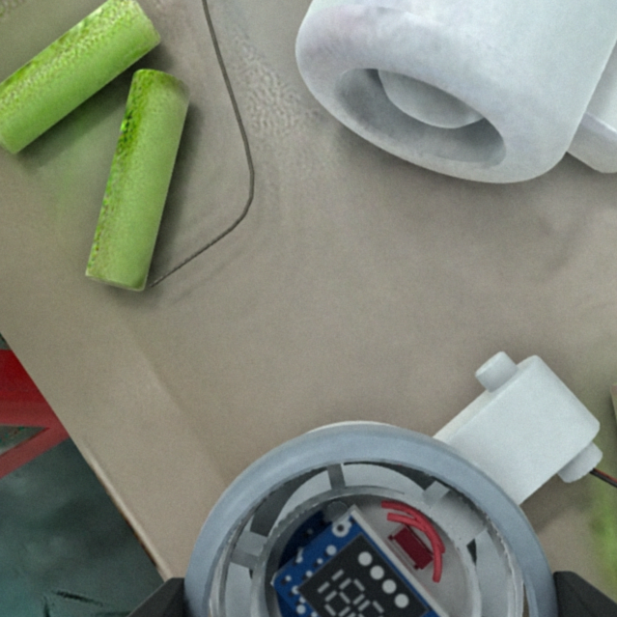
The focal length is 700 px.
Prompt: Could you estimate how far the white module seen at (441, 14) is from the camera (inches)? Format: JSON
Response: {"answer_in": 4.7}

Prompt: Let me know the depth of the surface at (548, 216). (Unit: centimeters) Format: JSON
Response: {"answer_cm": 17.2}

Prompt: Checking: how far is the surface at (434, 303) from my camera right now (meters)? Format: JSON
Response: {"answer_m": 0.172}

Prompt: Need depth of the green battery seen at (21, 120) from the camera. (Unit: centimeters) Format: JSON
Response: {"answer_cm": 17.0}

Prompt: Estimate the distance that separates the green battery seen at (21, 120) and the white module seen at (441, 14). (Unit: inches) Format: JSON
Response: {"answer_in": 4.1}

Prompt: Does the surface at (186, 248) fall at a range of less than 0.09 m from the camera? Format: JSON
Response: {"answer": false}

